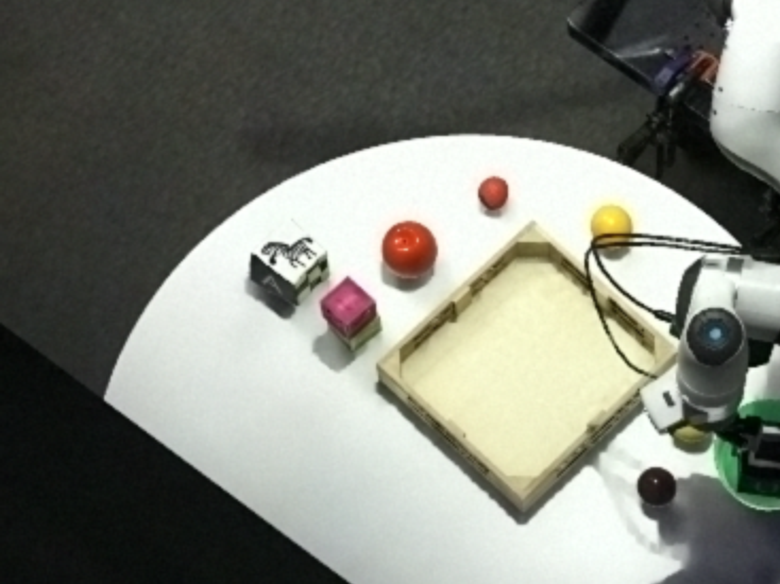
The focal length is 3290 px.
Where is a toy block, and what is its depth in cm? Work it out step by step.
Pixel: (772, 466)
Endpoints: (774, 496), (778, 423)
Size in pixels = sqrt((778 - 774)**2 + (496 - 423)**2) = 73 px
Physical size ~ 10.0 cm
Distance = focal length * physical size / size in pixels = 3290 * 10.0 / 73 = 450.7 cm
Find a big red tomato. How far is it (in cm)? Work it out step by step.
Pixel: (413, 243)
Endpoints: (389, 229), (429, 269)
Size in pixels = sqrt((429 - 389)**2 + (269 - 229)**2) = 57 px
Physical size ~ 7.7 cm
Distance = focal length * physical size / size in pixels = 3290 * 7.7 / 57 = 444.4 cm
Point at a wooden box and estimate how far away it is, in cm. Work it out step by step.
Pixel: (492, 381)
Endpoints: (452, 292), (596, 443)
Size in pixels = sqrt((596 - 452)**2 + (443 - 292)**2) = 209 px
Physical size ~ 29.0 cm
Distance = focal length * physical size / size in pixels = 3290 * 29.0 / 209 = 456.5 cm
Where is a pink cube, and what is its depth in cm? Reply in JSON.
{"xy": [353, 311], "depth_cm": 441.7}
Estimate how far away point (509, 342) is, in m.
4.51
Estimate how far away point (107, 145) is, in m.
5.47
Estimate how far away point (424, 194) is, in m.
4.61
